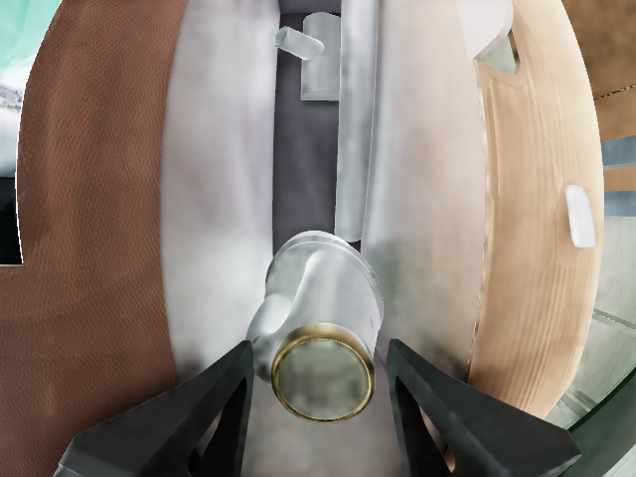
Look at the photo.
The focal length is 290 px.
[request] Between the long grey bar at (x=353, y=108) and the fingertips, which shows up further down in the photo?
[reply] the fingertips
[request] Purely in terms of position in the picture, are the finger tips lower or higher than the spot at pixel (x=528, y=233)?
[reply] lower
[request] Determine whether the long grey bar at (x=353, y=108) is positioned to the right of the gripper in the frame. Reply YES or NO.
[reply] YES
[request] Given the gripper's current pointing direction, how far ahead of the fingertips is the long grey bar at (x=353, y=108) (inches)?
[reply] 5.0
